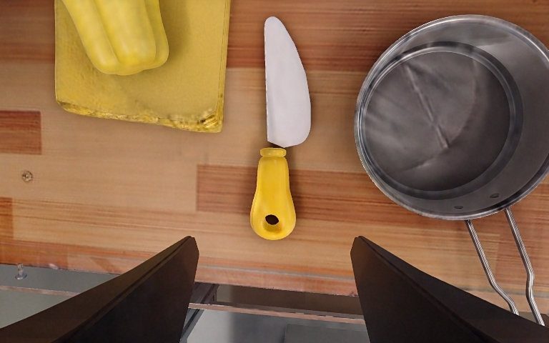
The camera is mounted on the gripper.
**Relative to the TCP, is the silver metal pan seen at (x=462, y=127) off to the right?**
yep

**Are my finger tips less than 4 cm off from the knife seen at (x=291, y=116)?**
nope

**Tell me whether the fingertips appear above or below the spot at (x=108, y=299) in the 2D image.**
above

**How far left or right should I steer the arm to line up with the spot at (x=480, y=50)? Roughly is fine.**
11 cm right

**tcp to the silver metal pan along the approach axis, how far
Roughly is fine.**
around 8 cm

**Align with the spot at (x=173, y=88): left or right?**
left

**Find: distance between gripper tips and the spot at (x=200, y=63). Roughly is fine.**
around 13 cm

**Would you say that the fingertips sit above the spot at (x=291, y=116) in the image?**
nope

